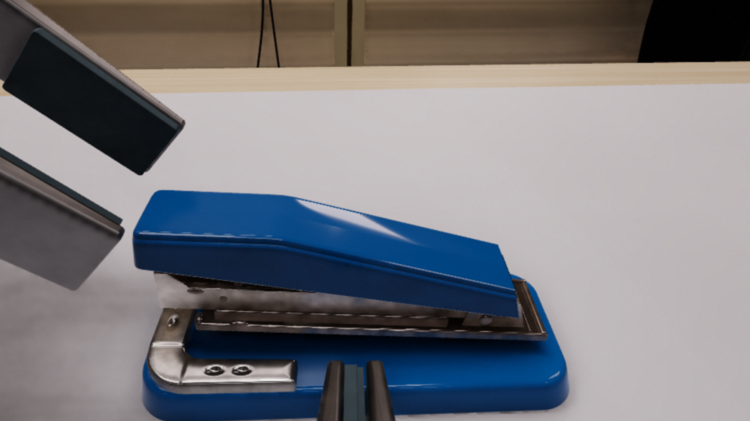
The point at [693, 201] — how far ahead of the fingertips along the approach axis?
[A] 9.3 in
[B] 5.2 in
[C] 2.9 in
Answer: [B] 5.2 in
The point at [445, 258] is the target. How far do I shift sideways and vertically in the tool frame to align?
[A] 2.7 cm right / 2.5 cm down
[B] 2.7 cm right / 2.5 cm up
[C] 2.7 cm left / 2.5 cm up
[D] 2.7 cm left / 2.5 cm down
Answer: [B] 2.7 cm right / 2.5 cm up
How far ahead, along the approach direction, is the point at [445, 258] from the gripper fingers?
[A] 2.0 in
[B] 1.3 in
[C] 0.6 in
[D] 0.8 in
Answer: [B] 1.3 in
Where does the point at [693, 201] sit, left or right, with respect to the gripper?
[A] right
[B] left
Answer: [A] right
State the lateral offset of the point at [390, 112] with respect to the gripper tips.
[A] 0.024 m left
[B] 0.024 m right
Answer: [B] 0.024 m right
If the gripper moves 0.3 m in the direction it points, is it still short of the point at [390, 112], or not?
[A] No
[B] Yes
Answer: [A] No
